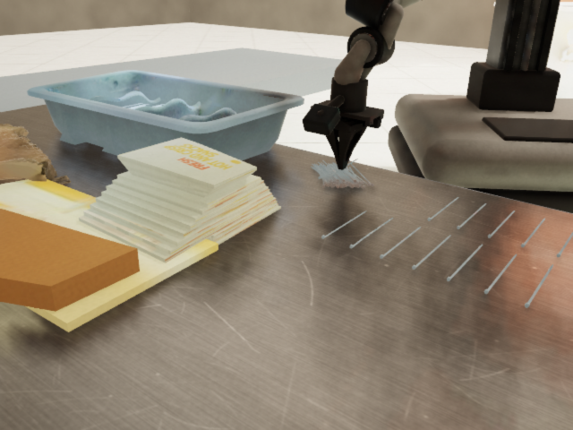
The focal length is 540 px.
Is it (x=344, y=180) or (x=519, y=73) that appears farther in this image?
(x=519, y=73)

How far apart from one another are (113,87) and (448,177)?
30.63 inches

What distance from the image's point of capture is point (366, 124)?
0.809m

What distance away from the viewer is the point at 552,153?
92.7 centimetres

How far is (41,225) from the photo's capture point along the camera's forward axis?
622 millimetres

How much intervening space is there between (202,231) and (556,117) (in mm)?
836

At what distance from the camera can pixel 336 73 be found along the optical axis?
0.811m

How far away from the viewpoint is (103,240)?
0.590 metres

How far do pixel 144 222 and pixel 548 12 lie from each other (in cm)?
92.0

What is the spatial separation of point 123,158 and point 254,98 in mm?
387

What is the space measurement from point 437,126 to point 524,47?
0.956ft

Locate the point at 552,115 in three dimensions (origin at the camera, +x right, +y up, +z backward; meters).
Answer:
(0.561, 0.210, -1.137)

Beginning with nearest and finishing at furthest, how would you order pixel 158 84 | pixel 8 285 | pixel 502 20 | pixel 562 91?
1. pixel 8 285
2. pixel 502 20
3. pixel 158 84
4. pixel 562 91

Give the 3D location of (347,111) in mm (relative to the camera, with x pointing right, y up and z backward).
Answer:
(94, 158, -825)

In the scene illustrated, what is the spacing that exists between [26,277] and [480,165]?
732 mm

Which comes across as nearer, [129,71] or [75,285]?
[75,285]

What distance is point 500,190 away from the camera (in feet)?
3.164

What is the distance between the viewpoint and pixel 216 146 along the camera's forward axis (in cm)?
87.9

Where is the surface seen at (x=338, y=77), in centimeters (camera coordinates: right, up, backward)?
(7.8, 20.6, -80.7)

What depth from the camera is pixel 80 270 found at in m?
0.529

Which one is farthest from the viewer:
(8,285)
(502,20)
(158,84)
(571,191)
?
(158,84)

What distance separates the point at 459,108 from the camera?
1176mm

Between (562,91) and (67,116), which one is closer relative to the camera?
(67,116)
